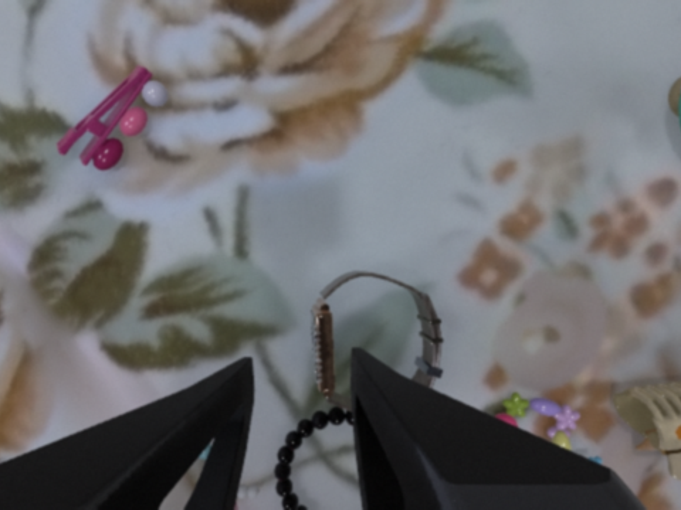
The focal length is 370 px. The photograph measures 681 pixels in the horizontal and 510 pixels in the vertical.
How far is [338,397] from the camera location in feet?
0.517

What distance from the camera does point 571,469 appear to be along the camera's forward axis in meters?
0.039

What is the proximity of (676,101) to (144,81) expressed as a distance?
0.227m

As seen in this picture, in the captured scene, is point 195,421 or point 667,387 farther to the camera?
point 667,387

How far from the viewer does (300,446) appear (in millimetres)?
163

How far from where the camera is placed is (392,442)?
0.187 ft

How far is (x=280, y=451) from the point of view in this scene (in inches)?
6.42

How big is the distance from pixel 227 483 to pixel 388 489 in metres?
0.037

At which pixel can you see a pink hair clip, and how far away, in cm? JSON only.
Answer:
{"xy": [129, 91], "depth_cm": 15.2}

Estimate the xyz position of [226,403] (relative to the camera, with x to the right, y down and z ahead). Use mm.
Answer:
(-26, 33, 81)

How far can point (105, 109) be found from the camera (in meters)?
0.144

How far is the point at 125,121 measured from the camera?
0.486 ft

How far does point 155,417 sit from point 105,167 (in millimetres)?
134

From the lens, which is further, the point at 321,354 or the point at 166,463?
the point at 321,354

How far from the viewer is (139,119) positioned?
0.492 ft

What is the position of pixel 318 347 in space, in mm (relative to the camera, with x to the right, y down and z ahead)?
(-9, 37, 144)

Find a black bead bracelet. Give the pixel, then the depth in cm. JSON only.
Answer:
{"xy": [284, 462], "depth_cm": 16.1}

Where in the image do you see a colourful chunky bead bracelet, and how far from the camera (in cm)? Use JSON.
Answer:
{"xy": [566, 415], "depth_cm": 16.7}

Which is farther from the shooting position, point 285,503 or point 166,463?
point 285,503
